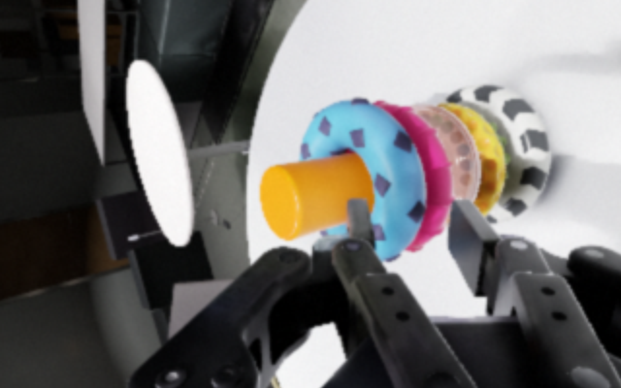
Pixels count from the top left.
[INFO] estimated depth of the blue ring at x=379, y=130: 21.6 cm.
[INFO] the point at x=352, y=74 camera distance: 44.7 cm.
[INFO] distance from camera to the point at x=394, y=367: 7.6 cm.
[INFO] the point at x=301, y=264 z distance from camera: 11.6 cm.
[INFO] the blue ring at x=379, y=130 ↔ the point at x=301, y=264 distance: 11.8 cm.
